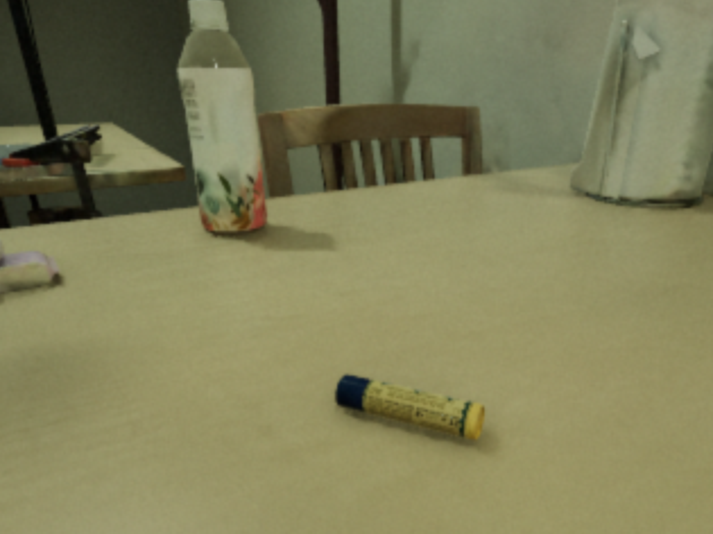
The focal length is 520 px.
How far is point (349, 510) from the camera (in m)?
0.19
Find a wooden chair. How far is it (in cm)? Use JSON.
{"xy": [365, 125], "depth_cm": 98.8}
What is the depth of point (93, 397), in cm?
26.0
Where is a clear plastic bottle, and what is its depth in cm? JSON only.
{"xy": [216, 107], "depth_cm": 47.7}
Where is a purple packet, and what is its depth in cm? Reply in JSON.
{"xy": [41, 268], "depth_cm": 39.3}
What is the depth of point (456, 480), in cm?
20.7
